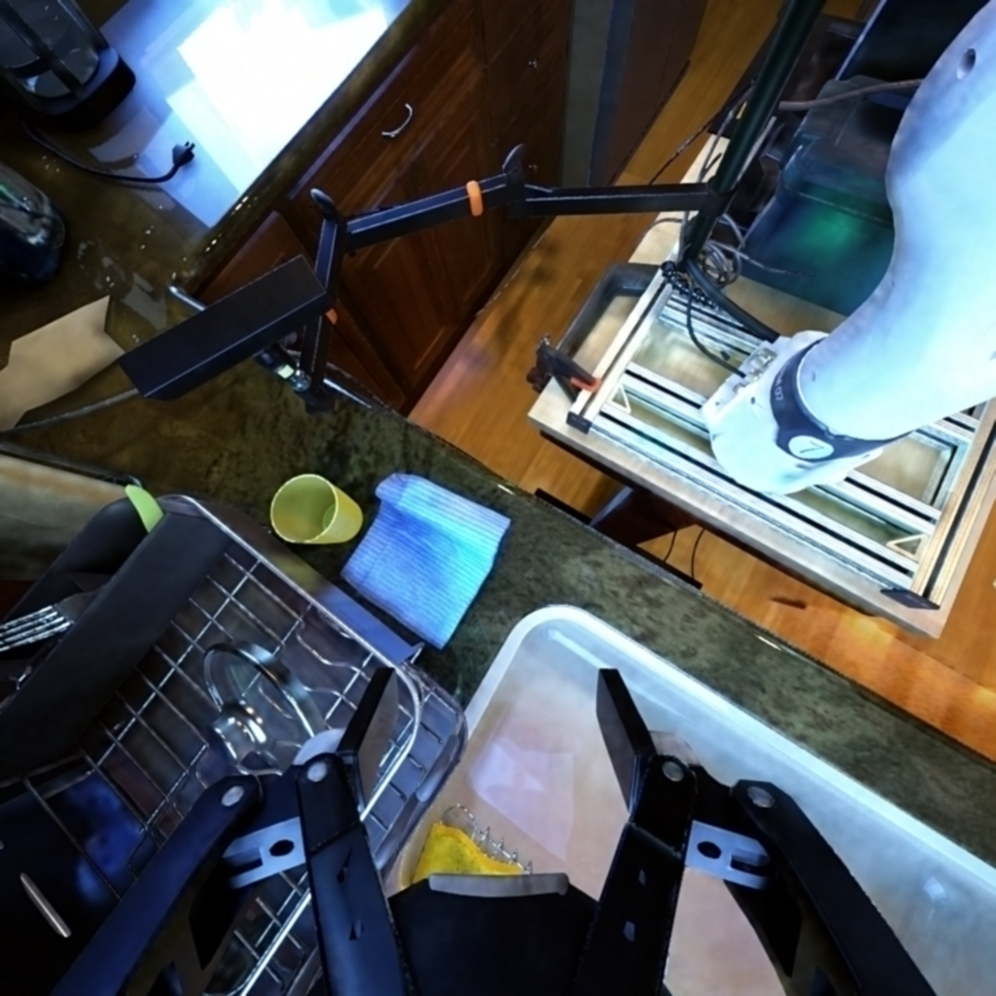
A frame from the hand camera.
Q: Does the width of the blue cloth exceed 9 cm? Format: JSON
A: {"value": true}
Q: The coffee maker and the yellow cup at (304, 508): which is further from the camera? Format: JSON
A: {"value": "coffee maker"}
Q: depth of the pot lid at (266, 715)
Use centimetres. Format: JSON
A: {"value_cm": 30.9}
